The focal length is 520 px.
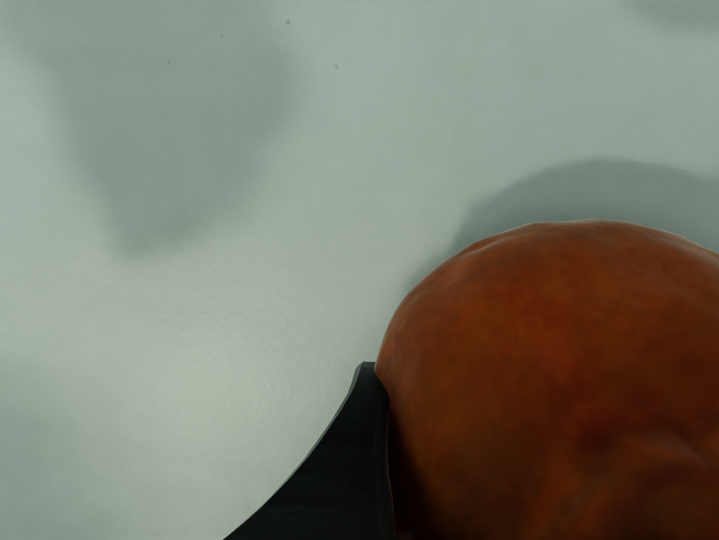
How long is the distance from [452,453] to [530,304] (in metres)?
0.03

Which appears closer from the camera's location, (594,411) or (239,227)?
(594,411)

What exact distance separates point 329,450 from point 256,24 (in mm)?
117

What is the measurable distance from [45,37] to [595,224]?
0.15m

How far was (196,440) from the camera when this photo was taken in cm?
15.6

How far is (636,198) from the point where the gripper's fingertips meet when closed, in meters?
0.06

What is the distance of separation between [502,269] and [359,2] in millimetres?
93

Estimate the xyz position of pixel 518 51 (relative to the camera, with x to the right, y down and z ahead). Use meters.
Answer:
(0.043, -0.058, 0.139)

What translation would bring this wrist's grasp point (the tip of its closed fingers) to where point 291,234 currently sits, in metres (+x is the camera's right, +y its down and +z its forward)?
(-0.065, -0.041, 0.034)

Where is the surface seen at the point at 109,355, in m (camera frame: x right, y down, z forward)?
(-0.074, 0.025, 0.155)

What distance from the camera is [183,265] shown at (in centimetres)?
15.1

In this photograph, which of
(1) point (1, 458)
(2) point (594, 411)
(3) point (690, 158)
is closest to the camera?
(2) point (594, 411)

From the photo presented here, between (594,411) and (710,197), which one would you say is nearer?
(594,411)

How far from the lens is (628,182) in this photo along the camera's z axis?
14.0cm

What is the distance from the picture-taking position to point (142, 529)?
161 mm

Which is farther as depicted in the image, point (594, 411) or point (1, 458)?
point (1, 458)

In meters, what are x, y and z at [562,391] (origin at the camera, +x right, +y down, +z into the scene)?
(0.027, 0.016, 0.069)

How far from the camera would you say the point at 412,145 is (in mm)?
143

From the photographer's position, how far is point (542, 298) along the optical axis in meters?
0.08

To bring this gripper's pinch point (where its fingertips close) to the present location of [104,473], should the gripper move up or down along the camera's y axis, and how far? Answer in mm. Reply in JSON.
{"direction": "down", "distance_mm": 31}

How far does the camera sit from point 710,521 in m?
0.05

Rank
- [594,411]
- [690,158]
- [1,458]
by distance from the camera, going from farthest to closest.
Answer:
[1,458] → [690,158] → [594,411]

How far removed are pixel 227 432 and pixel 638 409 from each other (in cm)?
12.0

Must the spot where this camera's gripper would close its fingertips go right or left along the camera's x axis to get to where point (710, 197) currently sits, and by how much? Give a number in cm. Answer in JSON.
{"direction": "right", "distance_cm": 4.9}

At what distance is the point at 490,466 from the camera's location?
6.8 cm

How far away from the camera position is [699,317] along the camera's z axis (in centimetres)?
7.5

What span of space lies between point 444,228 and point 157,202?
3.22 inches
